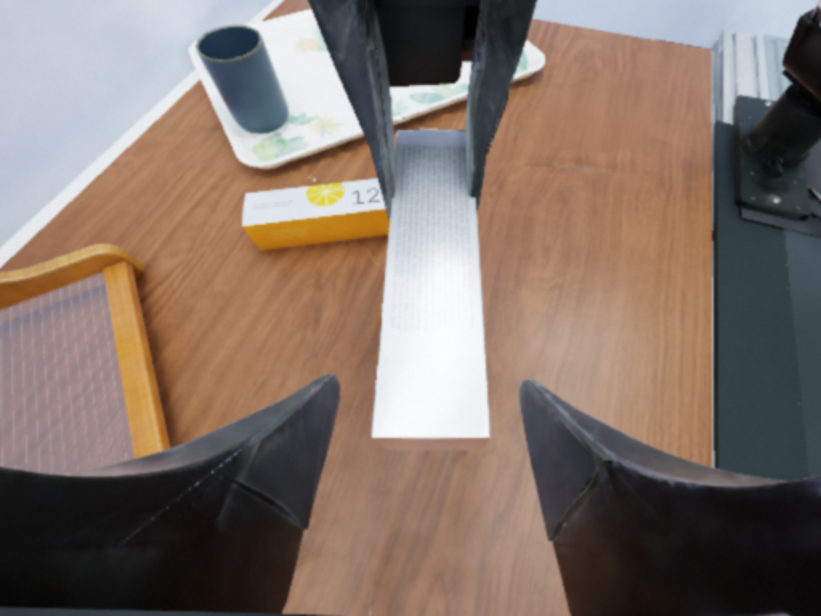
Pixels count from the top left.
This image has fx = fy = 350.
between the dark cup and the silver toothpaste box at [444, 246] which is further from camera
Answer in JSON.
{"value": "dark cup"}
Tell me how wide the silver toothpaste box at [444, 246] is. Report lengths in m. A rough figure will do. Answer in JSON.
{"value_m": 0.04}
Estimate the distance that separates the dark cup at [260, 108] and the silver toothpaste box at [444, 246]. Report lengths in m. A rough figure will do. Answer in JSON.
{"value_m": 0.40}
